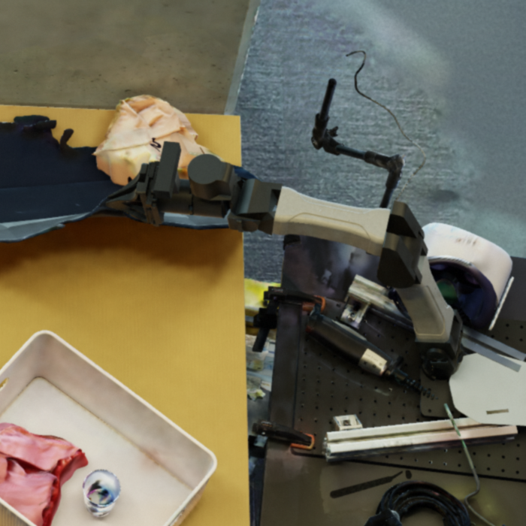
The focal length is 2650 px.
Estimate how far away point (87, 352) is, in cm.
460.4
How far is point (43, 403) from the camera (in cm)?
454.3
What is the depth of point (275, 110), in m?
5.71
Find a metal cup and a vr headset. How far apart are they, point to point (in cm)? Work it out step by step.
Metal cup: at (101, 494), depth ~ 447.7 cm
Vr headset: at (467, 269), depth ~ 456.9 cm
Gap across the image ~ 73.6 cm
Depth gap = 456.9 - 447.7 = 9.2 cm
Straight-line distance = sqrt(gap across the image**2 + depth gap**2) = sqrt(73.6**2 + 9.2**2) = 74.2 cm
